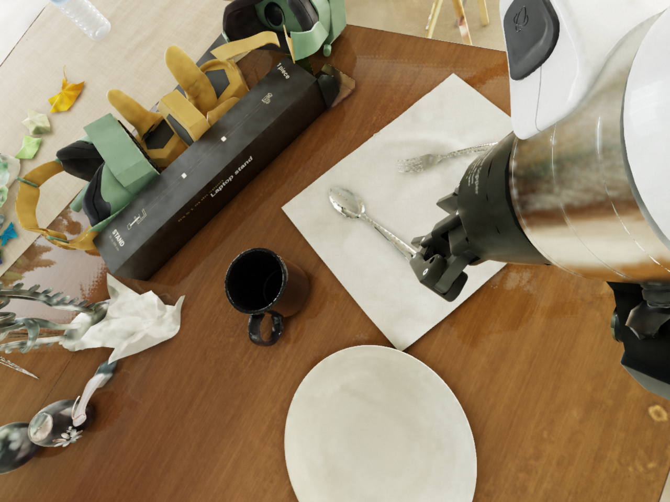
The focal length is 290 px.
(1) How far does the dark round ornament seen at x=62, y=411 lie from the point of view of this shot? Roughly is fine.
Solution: 43 centimeters
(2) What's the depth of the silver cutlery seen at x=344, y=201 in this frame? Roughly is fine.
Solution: 45 centimeters
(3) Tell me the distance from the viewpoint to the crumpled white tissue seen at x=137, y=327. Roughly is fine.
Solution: 46 centimeters
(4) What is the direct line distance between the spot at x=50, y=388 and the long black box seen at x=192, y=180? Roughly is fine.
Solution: 44 centimeters
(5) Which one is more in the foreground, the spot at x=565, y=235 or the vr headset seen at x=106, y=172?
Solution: the spot at x=565, y=235
